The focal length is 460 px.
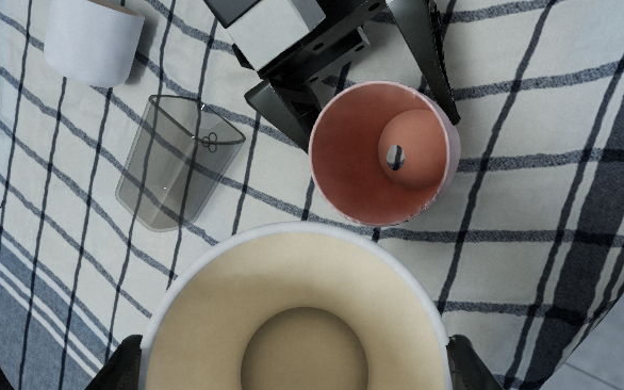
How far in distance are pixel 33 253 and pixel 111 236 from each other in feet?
0.379

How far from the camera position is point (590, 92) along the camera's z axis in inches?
10.75

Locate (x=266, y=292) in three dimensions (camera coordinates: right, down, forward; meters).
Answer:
(-0.016, 0.034, 0.162)

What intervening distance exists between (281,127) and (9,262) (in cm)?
42.5

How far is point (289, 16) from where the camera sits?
177 mm

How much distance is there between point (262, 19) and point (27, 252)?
457 millimetres

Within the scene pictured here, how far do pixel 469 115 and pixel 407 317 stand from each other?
21.8 cm

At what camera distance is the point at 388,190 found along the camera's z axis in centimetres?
31.1

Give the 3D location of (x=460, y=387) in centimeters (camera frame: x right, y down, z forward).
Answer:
(3.1, 4.1, 9.7)

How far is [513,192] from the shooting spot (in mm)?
302

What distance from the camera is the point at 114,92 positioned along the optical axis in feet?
1.419

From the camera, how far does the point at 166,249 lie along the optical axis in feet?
1.410

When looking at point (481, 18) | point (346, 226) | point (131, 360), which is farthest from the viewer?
point (346, 226)

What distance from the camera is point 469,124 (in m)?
0.309

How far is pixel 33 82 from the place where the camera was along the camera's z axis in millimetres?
472

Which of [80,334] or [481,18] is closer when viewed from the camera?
[481,18]

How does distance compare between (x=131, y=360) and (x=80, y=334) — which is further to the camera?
(x=80, y=334)
